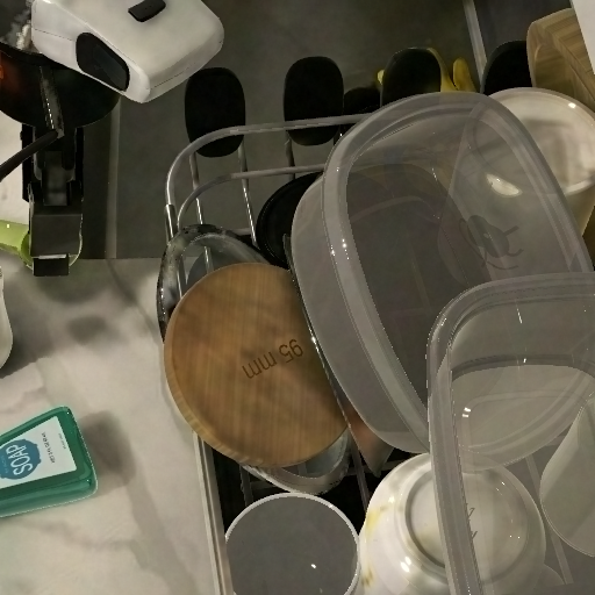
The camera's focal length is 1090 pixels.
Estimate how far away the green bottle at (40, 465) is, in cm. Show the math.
True span ≈ 5.0 cm
Edges: (29, 420), (50, 506)
Apparent span = √((50 − 29)² + (506 − 420)²) = 89 px
Distance from the camera = focal length × true span ÷ apparent span = 1090 × 5.0 ÷ 89 = 61.2 cm
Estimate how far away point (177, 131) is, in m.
1.100
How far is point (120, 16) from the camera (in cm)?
51.7
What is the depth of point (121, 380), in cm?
66.5
